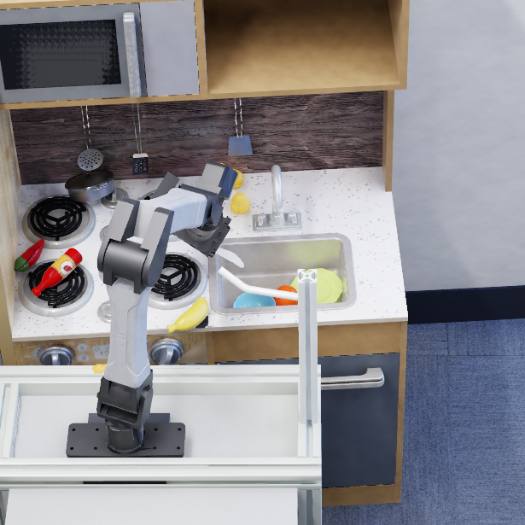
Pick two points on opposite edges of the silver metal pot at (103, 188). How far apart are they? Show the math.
Actual span ≈ 8.8 cm
Opposite edges: (69, 195), (114, 184)
Span in pixels = √((114 - 69)² + (195 - 184)²) = 46 px
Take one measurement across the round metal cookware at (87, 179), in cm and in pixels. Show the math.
Actual span ≈ 9.3 cm
Opposite edges: (64, 184), (113, 174)
Span in pixels = √((113 - 64)² + (184 - 174)²) = 50 px
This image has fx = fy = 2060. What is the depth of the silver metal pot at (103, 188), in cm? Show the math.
Depth = focal length × actual span / span in pixels = 2060 × 8.8 / 46 = 394.1 cm
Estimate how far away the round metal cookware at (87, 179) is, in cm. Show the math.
Depth = focal length × actual span / span in pixels = 2060 × 9.3 / 50 = 383.2 cm
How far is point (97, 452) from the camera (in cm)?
346.9
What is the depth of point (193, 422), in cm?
356.0
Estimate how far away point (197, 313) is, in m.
3.677
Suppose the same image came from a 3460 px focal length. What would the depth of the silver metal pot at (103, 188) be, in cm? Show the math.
Depth = focal length × actual span / span in pixels = 3460 × 8.8 / 46 = 661.9 cm
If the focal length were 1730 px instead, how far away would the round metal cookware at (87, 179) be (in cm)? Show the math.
Depth = focal length × actual span / span in pixels = 1730 × 9.3 / 50 = 321.8 cm
